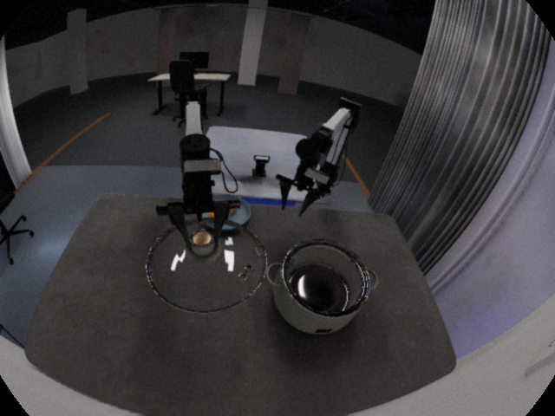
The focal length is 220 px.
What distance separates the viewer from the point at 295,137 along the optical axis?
1.459 metres

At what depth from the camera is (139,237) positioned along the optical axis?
0.669 m

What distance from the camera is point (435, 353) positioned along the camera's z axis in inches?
18.98

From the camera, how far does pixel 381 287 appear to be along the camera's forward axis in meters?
0.676

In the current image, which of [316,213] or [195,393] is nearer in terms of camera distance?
[195,393]

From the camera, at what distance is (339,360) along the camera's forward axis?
0.475m

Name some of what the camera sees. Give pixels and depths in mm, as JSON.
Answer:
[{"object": "green steamer", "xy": [321, 267], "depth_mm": 655}]

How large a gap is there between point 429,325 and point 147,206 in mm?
1136

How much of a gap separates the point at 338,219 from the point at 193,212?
2.136 feet

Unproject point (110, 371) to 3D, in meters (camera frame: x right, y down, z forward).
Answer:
(-0.411, 0.402, 0.333)

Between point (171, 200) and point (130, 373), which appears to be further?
point (171, 200)

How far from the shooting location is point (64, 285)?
1.475ft

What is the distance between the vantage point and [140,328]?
1.469 feet

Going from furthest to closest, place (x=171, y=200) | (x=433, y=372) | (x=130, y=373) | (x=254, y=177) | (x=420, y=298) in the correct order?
(x=254, y=177)
(x=171, y=200)
(x=420, y=298)
(x=433, y=372)
(x=130, y=373)

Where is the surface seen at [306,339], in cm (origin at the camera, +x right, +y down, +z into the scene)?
(7.7, 34.8, 51.8)

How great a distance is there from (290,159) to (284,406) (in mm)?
1128

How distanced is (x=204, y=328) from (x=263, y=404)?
0.245m

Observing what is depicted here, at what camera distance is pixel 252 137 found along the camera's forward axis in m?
1.355
